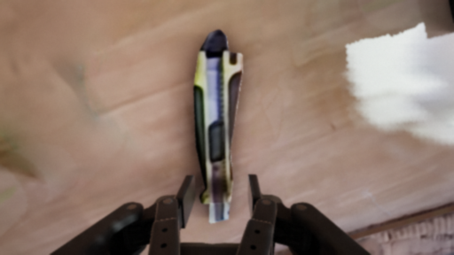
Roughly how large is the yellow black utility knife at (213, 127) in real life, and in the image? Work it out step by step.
Physical span ≈ 13.6 cm
Edges: (207, 203), (222, 31)
Span in pixels = √((222 − 207)² + (203 − 31)²) = 173 px
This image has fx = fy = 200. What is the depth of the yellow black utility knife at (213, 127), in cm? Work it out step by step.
Distance from the camera = focal length × physical span ÷ span in pixels = 200 × 13.6 ÷ 173 = 15.7 cm
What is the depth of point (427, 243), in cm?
19.6
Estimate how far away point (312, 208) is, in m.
0.11
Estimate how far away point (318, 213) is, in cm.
10.1
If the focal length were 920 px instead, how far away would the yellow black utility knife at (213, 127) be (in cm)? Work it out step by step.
Distance from the camera = focal length × physical span ÷ span in pixels = 920 × 13.6 ÷ 173 = 72.3 cm
